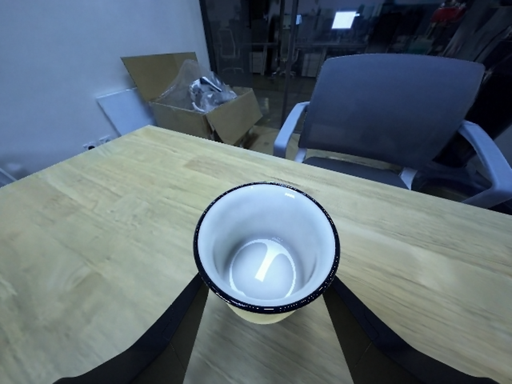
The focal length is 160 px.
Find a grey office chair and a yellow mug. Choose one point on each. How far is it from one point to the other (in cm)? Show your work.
Grey office chair: pixel (380, 90), depth ≈ 56.7 cm
Yellow mug: pixel (274, 226), depth ≈ 17.5 cm
Gap in the image plane ≈ 57.8 cm
Depth gap = 56.7 - 17.5 = 39.2 cm
Distance = √(gap in the image plane² + depth gap²) = √(57.8² + 39.2²) = 69.8 cm
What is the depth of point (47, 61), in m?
0.871
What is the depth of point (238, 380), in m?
0.128
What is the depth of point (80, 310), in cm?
16.2
